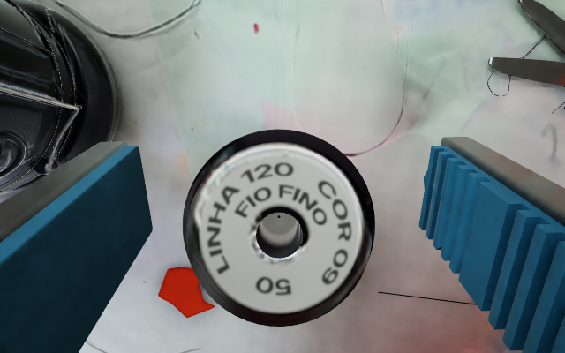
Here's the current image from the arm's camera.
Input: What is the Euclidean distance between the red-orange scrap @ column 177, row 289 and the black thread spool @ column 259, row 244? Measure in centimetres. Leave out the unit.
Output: 12.6
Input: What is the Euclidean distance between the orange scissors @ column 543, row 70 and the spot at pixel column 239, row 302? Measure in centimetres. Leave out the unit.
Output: 18.5
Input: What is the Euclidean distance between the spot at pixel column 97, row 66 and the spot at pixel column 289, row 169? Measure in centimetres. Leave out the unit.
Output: 13.7
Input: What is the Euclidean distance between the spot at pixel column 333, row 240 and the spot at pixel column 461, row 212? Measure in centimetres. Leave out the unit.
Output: 2.5
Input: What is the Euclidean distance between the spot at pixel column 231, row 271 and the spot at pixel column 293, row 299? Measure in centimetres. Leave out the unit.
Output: 1.2
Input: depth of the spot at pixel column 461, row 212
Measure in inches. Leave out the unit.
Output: 2.6
